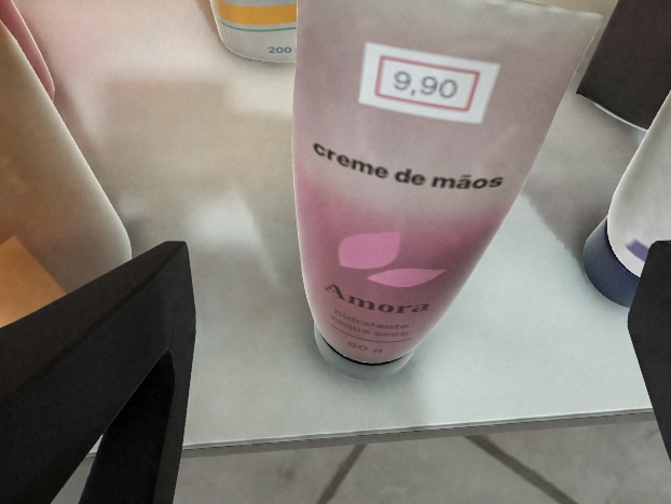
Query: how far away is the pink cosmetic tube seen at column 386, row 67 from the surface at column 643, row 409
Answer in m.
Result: About 0.163 m apart.
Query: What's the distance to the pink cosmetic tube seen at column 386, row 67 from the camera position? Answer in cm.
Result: Looks like 9.8 cm.
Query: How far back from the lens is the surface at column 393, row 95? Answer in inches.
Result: I'd estimate 4.0 in.
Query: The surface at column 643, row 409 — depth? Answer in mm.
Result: About 212 mm.
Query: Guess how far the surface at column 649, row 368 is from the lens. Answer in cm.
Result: It's about 8.7 cm away.
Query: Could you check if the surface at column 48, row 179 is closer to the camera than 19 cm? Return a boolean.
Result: True
